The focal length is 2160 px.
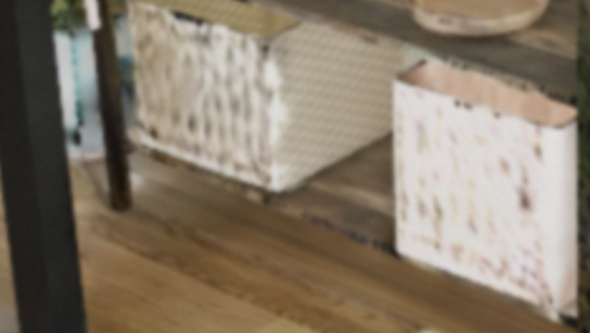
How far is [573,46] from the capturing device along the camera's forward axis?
2647 millimetres

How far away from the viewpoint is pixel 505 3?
2.758 meters

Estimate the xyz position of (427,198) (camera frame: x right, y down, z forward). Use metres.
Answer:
(0.168, 0.040, 2.752)

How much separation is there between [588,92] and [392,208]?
51.9 centimetres

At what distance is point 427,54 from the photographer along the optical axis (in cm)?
266.5

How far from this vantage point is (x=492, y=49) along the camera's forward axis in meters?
2.654

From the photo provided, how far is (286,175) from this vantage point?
2.999m

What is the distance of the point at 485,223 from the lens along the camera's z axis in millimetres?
2698

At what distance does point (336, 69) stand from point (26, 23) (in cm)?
64.7

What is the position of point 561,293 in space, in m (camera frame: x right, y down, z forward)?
(0.327, 0.156, 2.669)

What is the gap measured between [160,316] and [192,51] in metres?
0.369

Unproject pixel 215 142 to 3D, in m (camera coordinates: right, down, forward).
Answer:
(-0.112, -0.034, 3.042)

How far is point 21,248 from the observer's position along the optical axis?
2.639 metres

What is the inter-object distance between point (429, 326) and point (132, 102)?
2.440 ft

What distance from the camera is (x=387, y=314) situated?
2.927m

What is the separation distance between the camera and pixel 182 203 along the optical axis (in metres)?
3.248

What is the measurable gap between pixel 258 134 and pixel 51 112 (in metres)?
0.484
